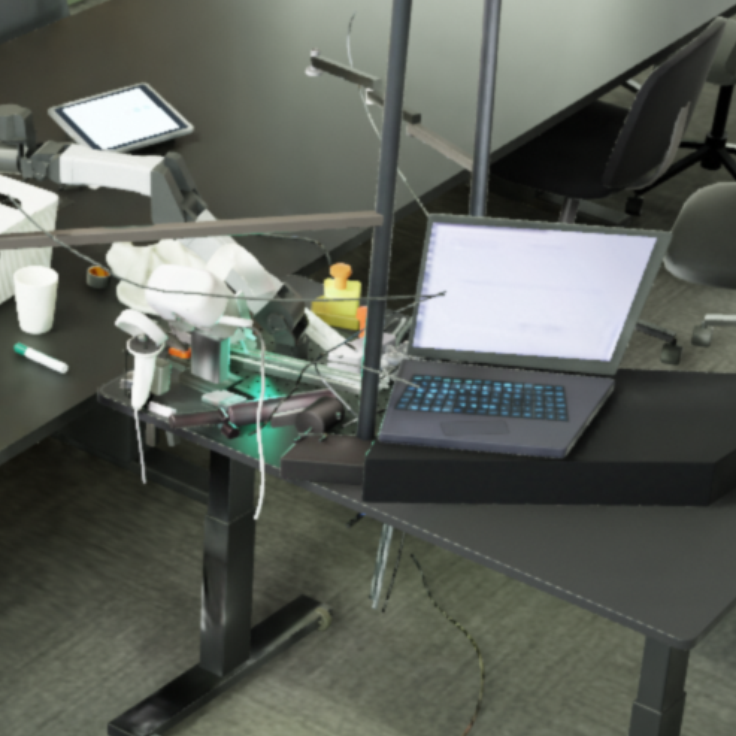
Tell me which of the tablet at column 108, row 114 and the white cup at column 33, row 278 is more distant from the lens.
Answer: The tablet.
Depth reading at the surface at column 394, row 612 (m)? A rough figure will do.
Answer: That's 4.9 m.
is the white vr controller at column 144, row 336 closer than 7.7 m to the camera
Reply YES or NO.
Answer: YES
Quick check: how far is the tablet at column 108, row 114 from the white vr controller at column 144, row 336 (m)? A rough figure will do.
Answer: roughly 1.2 m
What's the depth to the laptop at column 591, row 303 (m)? A rough figure will do.
Answer: Looks like 4.0 m.
What's the z-distance of the surface at column 97, row 535 from the camera (m)? A rough figure will do.
Answer: Estimated at 5.1 m.
